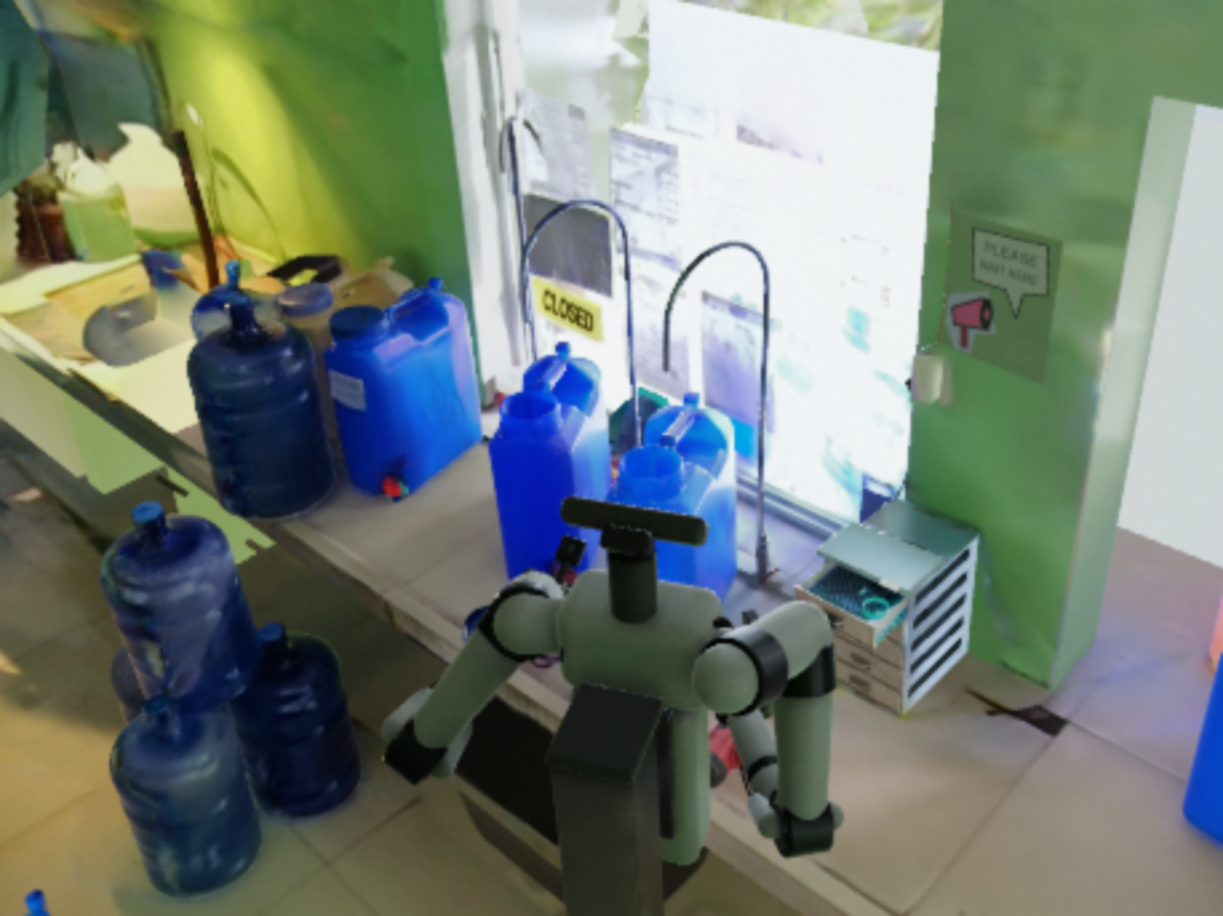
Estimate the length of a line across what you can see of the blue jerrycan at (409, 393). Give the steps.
Real span: about 34.1 cm
Endpoints: (334, 409), (477, 380)
Span in pixels = sqrt((477 - 334)^2 + (409 - 380)^2) = 146 px
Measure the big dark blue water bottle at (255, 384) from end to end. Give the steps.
Real span: about 49.6 cm
Endpoints: (235, 296), (286, 517)
Span in pixels = sqrt((286 - 235)^2 + (517 - 296)^2) = 227 px
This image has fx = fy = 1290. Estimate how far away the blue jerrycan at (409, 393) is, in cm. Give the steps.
Depth = focal length * real span / span in pixels = 1290 * 34.1 / 146 = 301.3 cm
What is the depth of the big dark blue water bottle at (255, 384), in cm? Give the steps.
Depth = focal length * real span / span in pixels = 1290 * 49.6 / 227 = 281.9 cm
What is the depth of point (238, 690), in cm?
274.4
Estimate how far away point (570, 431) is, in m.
2.460
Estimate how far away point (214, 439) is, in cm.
273.9
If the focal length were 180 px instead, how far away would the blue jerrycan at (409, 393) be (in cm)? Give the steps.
Depth = focal length * real span / span in pixels = 180 * 34.1 / 146 = 42.0 cm
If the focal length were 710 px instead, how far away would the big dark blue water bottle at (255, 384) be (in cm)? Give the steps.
Depth = focal length * real span / span in pixels = 710 * 49.6 / 227 = 155.1 cm
